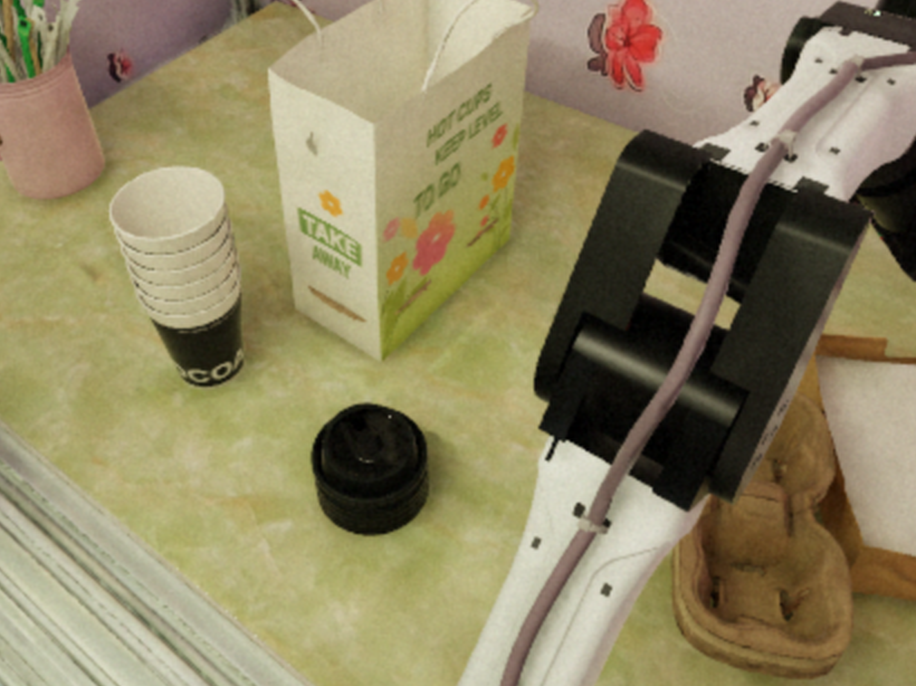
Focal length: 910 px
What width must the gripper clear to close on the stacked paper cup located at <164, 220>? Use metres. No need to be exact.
0.09
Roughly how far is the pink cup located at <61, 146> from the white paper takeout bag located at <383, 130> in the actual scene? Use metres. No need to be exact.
0.48
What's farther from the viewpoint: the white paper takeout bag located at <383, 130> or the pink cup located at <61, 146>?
pink cup
